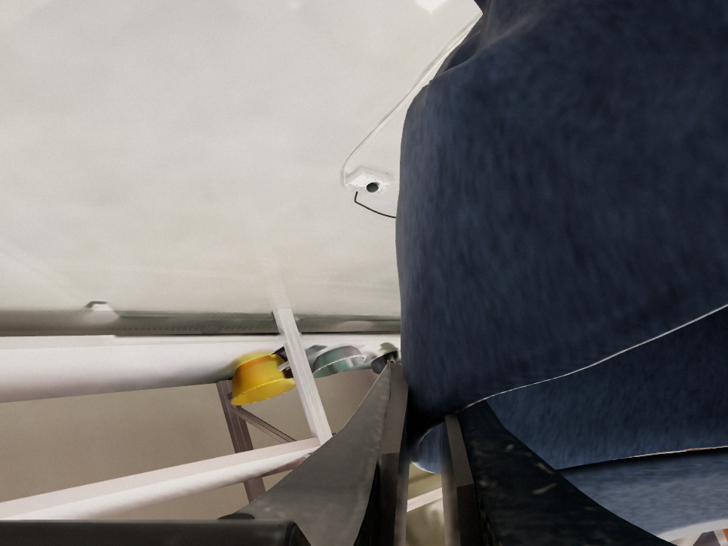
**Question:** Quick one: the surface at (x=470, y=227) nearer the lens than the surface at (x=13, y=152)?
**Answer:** yes

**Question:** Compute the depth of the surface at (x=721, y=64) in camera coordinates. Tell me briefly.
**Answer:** Roughly 0.073 m.

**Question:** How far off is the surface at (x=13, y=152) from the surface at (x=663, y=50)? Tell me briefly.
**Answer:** approx 1.682 m

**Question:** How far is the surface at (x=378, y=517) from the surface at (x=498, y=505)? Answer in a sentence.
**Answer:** It comes to 0.018 m.

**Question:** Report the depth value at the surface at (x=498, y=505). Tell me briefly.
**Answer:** 0.078 m.

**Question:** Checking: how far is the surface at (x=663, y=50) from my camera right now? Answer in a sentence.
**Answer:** The depth is 0.081 m.

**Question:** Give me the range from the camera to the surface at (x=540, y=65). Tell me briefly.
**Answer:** Maybe 0.092 m.

